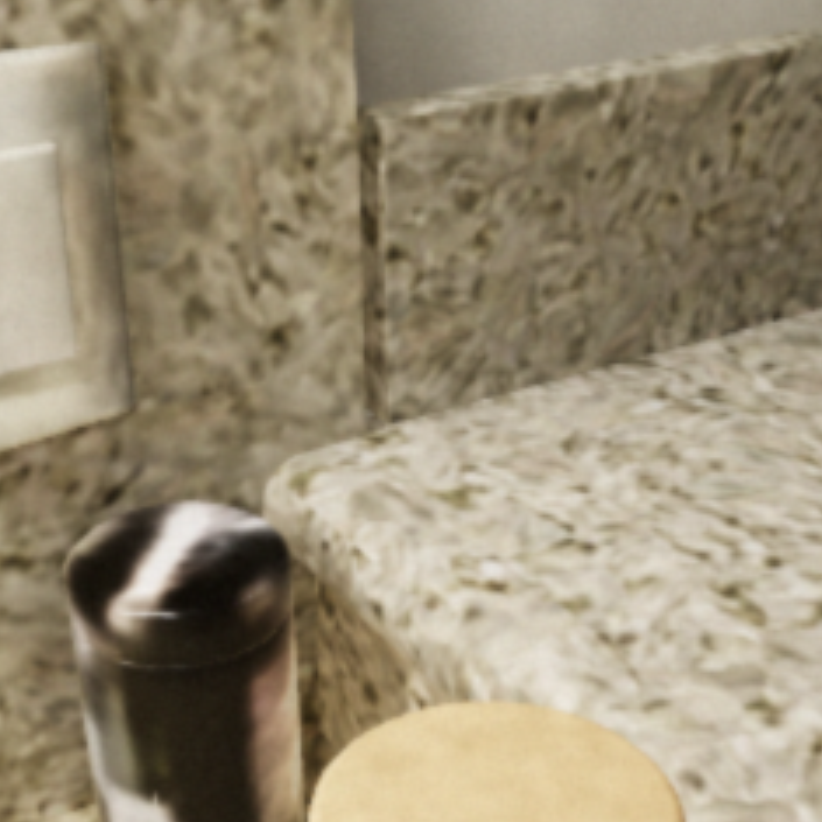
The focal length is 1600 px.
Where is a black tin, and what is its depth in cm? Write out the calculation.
Position in the image: (159, 578)
Endpoints: (84, 711), (297, 692)
Size in the image = sqrt((297 - 84)^2 + (711 - 692)^2) = 214 px
Actual size: about 6.8 cm
Distance from the camera = focal length * actual size / size in the image = 1600 * 6.8 / 214 = 50.8 cm
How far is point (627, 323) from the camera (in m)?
0.599
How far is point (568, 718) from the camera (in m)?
0.233
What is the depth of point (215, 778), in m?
0.503
